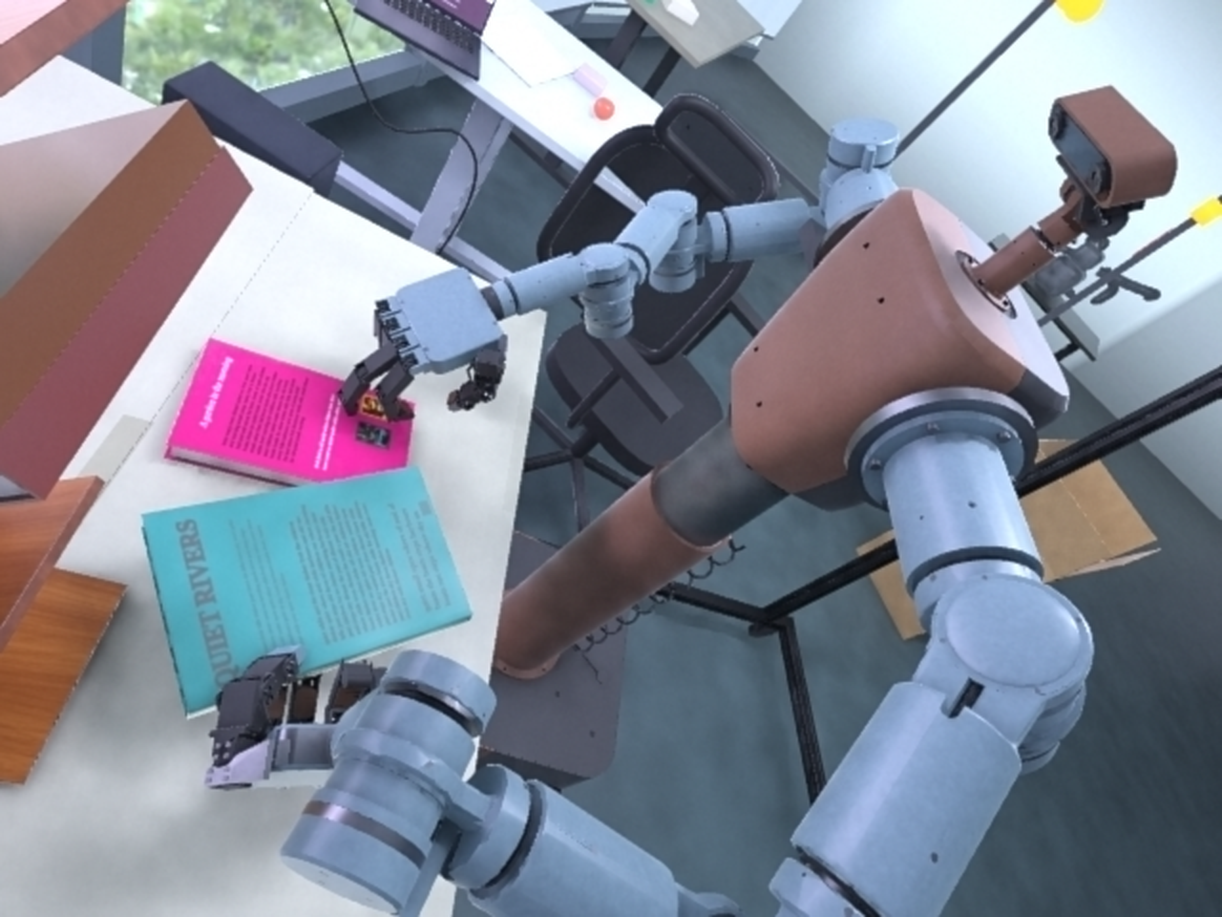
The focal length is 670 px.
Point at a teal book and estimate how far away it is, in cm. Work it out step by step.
Pixel: (392, 556)
Edge pixels: (271, 491), (330, 670)
Size in the image = √((330 − 271)² + (670 − 491)²) = 188 px
Actual size ≈ 17.2 cm
Distance = focal length × actual size ÷ size in the image = 670 × 17.2 ÷ 188 = 61.3 cm
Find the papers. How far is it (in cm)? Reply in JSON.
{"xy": [522, 41], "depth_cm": 169.7}
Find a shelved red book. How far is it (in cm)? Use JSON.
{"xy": [170, 268], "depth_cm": 33.0}
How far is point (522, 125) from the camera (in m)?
1.52
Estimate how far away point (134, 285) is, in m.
0.31
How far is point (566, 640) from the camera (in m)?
1.23
